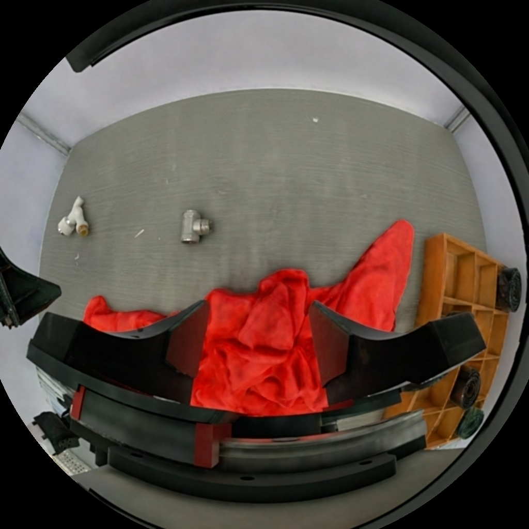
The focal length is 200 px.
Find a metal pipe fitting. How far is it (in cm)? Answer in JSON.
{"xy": [189, 230], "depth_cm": 24.2}
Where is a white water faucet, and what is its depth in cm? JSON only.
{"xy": [81, 227], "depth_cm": 26.3}
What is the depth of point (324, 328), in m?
0.11
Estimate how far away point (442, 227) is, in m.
0.24
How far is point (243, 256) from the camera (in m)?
0.26
